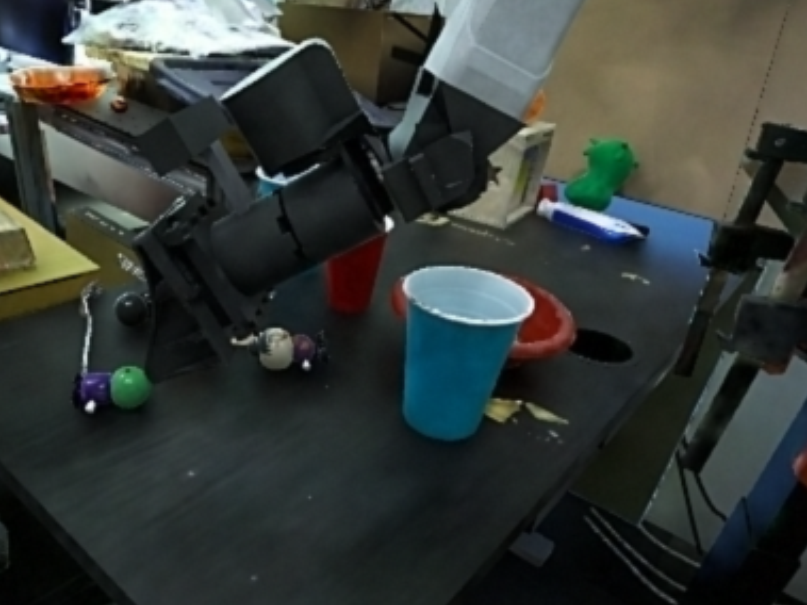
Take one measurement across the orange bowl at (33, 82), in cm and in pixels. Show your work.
Actual size ≈ 18.3 cm
Edges: (11, 85), (108, 85)
Size in the image = 108 - 11 = 97 px
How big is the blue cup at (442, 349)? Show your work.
Actual size ≈ 13.5 cm
Edges: (408, 422), (480, 270)
Size in the image = sqrt((480 - 408)^2 + (422 - 270)^2) = 168 px
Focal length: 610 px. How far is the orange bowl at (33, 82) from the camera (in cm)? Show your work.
Distance from the camera = focal length * actual size / size in the image = 610 * 18.3 / 97 = 115.1 cm
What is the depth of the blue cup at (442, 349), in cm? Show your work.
Distance from the camera = focal length * actual size / size in the image = 610 * 13.5 / 168 = 49.0 cm
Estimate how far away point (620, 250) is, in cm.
91.1
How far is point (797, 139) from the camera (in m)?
0.53
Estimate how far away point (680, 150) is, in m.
0.98
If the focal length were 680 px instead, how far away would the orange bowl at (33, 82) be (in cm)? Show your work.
Distance from the camera = focal length * actual size / size in the image = 680 * 18.3 / 97 = 128.3 cm
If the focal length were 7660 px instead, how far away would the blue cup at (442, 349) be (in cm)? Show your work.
Distance from the camera = focal length * actual size / size in the image = 7660 * 13.5 / 168 = 615.5 cm
